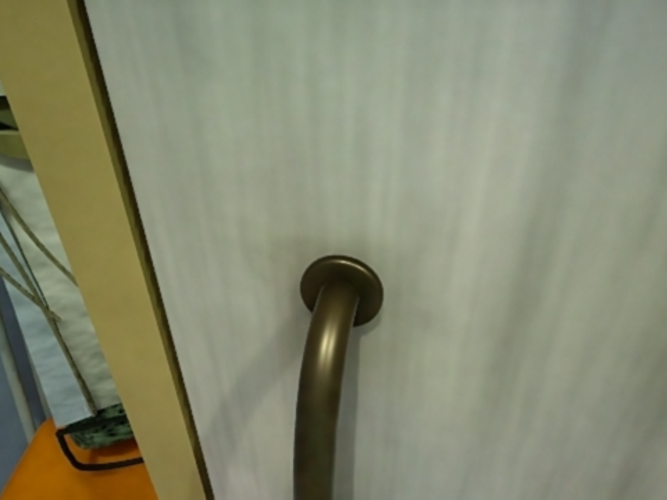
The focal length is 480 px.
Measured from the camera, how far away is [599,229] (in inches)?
3.24

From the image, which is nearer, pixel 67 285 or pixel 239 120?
pixel 239 120

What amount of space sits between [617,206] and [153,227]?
0.297ft

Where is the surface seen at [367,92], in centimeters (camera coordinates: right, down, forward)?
(0.6, -2.6, 7.9)

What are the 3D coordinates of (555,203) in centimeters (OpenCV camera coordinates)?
(3.8, -0.8, 8.2)

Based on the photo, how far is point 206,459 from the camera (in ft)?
0.50

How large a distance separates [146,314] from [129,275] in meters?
0.01

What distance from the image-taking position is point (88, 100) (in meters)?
0.09

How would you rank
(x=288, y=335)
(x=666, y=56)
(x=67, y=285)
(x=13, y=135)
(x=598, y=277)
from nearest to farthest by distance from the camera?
(x=666, y=56) → (x=598, y=277) → (x=288, y=335) → (x=13, y=135) → (x=67, y=285)

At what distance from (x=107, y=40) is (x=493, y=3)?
6.5 cm

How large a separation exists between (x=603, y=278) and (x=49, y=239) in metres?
0.36

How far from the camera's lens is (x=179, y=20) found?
79mm

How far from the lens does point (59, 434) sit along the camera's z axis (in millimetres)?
417

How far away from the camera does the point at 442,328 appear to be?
0.10 metres

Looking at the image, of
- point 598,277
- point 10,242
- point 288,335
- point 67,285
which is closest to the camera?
point 598,277

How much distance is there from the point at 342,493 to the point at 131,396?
0.230 feet

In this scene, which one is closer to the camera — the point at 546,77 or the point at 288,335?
the point at 546,77

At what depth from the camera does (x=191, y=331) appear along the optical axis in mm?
120

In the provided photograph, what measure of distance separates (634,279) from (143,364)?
0.392 ft

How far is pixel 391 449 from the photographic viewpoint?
0.13 m

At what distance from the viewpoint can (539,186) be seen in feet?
0.27

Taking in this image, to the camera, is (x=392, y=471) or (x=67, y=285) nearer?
(x=392, y=471)

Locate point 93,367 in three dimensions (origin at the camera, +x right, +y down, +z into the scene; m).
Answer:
(-0.208, 0.102, 0.410)
